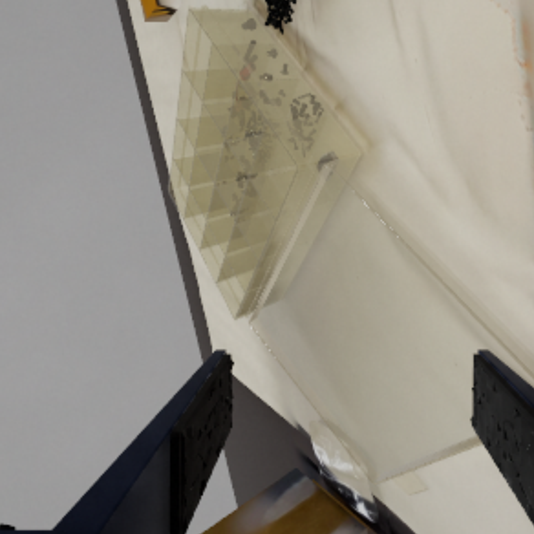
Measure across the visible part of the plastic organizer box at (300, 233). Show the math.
True span ≈ 39.9 cm
Edge pixels: (179, 87), (479, 449)
Apparent span = sqrt((479 - 179)^2 + (449 - 87)^2) = 470 px
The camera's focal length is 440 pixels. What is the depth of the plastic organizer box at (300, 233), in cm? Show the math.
Distance from the camera = focal length * true span / apparent span = 440 * 39.9 / 470 = 37.4 cm
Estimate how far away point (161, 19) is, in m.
0.538
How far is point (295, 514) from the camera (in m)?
0.460
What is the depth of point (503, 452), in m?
0.118
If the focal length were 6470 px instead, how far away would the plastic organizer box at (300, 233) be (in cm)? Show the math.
Distance from the camera = focal length * true span / apparent span = 6470 * 39.9 / 470 = 549.3 cm
